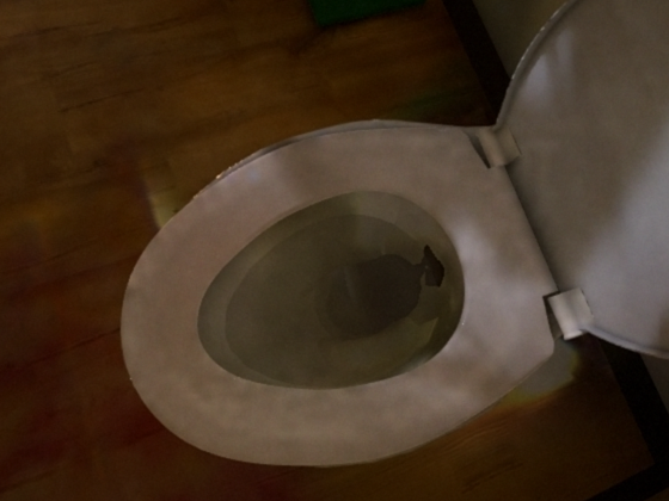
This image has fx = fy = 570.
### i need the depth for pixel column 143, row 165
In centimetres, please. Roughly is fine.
104

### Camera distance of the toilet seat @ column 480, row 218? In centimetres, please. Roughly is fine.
65

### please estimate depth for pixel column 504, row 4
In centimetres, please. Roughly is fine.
104

